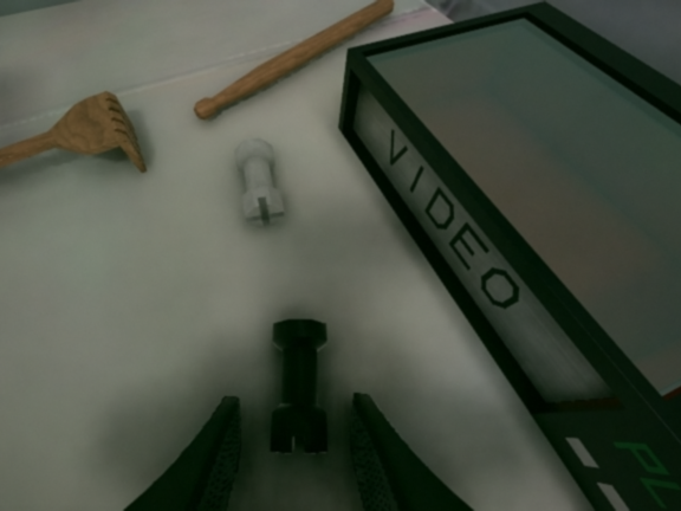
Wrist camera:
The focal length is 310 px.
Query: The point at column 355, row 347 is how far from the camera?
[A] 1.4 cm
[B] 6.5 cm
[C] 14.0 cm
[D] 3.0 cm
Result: [C] 14.0 cm
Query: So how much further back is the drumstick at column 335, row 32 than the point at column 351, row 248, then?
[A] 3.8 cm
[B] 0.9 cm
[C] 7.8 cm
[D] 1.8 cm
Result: [C] 7.8 cm
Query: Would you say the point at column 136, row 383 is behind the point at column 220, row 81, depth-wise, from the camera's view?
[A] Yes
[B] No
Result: [B] No
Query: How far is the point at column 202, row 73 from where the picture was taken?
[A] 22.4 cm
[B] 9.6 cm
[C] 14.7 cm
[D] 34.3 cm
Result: [A] 22.4 cm
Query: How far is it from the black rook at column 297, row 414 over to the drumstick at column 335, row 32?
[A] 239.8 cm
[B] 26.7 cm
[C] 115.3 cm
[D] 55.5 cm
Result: [B] 26.7 cm
